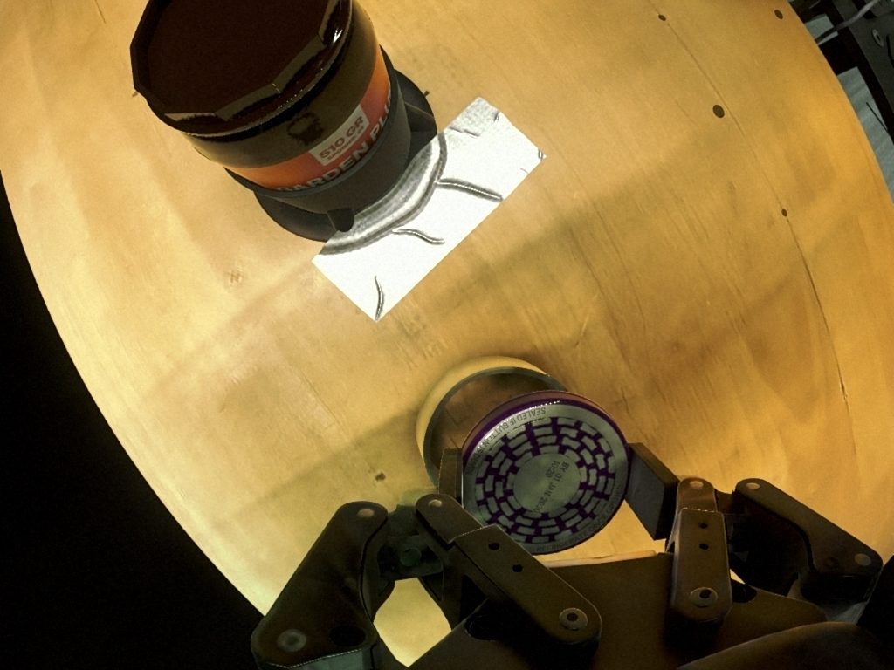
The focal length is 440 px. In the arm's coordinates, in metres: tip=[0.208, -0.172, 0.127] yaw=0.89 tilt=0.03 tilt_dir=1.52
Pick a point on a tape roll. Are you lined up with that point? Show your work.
Tape roll: pixel (440, 398)
Where the gripper would land: (514, 412)
Gap right in the image: about -0.040 m
Gap up in the image: about 0.014 m
Image right, in the arm's axes = (cos(yaw), sin(yaw)) = (cos(0.89), sin(0.89)) = (0.629, 0.777)
Image up, in the arm's axes = (-sin(yaw), cos(yaw)) = (-0.777, 0.629)
Move = gap right * image right + gap up * image up = -0.040 * (0.629, 0.777) + 0.014 * (-0.777, 0.629) = (-0.036, -0.022) m
Target = tip + move = (0.208, -0.172) + (-0.036, -0.022) = (0.172, -0.194) m
Length of the move = sqrt((-0.036)^2 + (-0.022)^2) = 0.042 m
Lined up (within 0.02 m)? 0.042 >= 0.02, so no
